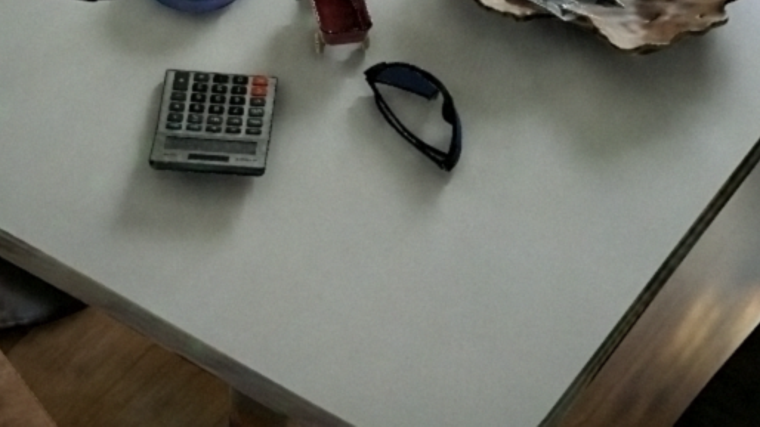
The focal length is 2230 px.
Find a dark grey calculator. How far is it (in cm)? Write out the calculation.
Position in the image: (188, 139)
Opposite edges: (158, 119), (271, 127)
Size in the image = √((271 - 158)² + (127 - 119)²) = 113 px
True size ≈ 10.2 cm
Distance = focal length × true size / size in the image = 2230 × 10.2 / 113 = 201.3 cm
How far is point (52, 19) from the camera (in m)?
2.11
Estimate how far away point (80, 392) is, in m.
2.71
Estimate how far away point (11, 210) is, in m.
1.93
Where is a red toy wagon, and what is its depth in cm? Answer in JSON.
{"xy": [345, 25], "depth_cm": 208.8}
